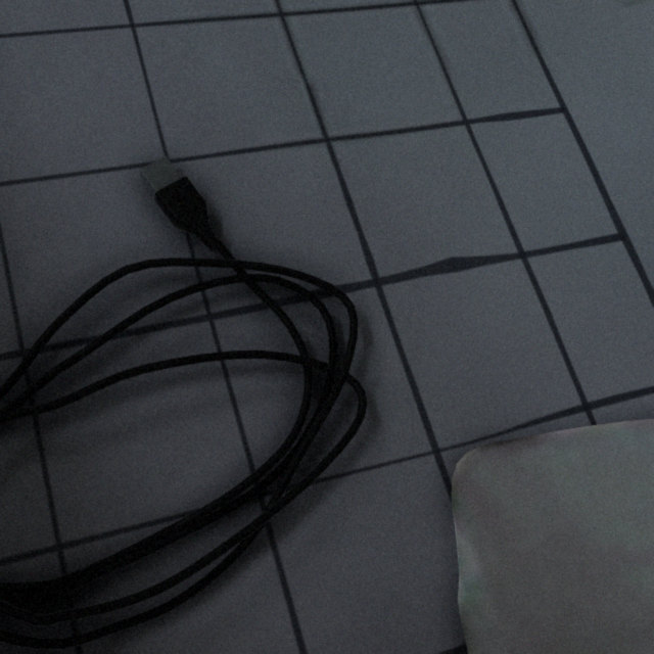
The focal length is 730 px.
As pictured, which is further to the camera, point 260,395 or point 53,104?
point 53,104

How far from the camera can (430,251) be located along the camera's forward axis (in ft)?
1.00

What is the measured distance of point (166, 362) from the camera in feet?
0.83

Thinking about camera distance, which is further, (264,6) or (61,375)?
(264,6)

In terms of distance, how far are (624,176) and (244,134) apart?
17.7 centimetres

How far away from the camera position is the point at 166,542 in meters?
0.24

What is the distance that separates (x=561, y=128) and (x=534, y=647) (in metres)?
0.23

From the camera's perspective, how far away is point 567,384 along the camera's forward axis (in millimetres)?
297

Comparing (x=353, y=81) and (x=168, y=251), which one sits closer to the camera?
(x=168, y=251)

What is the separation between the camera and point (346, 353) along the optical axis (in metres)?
0.27

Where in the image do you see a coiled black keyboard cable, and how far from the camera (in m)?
(175, 207), 0.279 m

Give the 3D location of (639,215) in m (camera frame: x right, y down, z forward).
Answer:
(0.143, -0.051, 0.334)

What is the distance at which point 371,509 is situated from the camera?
0.866ft

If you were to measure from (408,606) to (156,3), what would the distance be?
0.891ft

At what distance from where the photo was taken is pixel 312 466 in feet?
0.87

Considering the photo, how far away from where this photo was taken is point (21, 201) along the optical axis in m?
0.28

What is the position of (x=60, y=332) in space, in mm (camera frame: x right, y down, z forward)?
(-97, 2, 265)

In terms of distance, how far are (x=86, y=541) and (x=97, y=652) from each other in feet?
0.11
